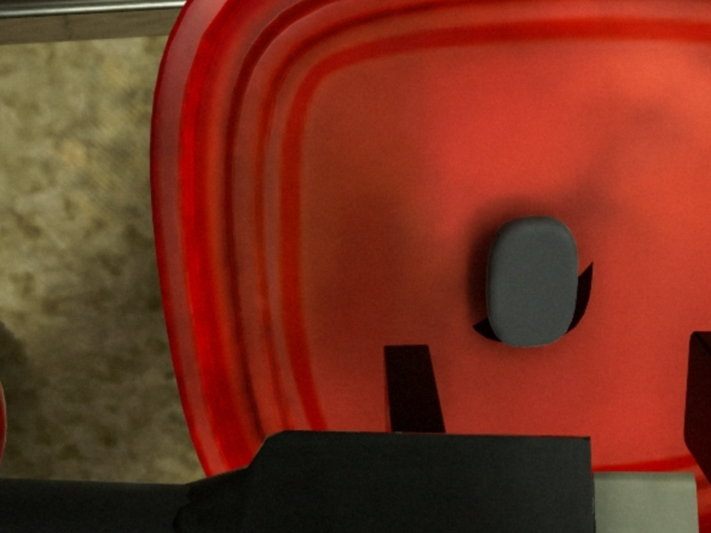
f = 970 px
- How much distance separates the camera from the surface at (394, 526) in centimetres? Answer in a sentence.
- The surface at (394, 526) lies at roughly 6.5 centimetres from the camera.
- How far is the surface at (139, 290) from me, looking through this camera in centimetres? Answer in a sentence.
- The camera depth at the surface at (139, 290) is 26.9 centimetres.
- Please report the distance between the lens and the surface at (144, 461). Use centimetres. Answer in a sentence.
- Looking through the camera, the surface at (144, 461) is about 29.3 centimetres away.
- What's the depth to the surface at (652, 499) in centimetres? Answer in a sentence.
- The camera sees the surface at (652, 499) at a depth of 6.5 centimetres.
- Say the depth of the surface at (542, 378). Use centimetres. Answer in a sentence.
- The camera depth at the surface at (542, 378) is 21.7 centimetres.
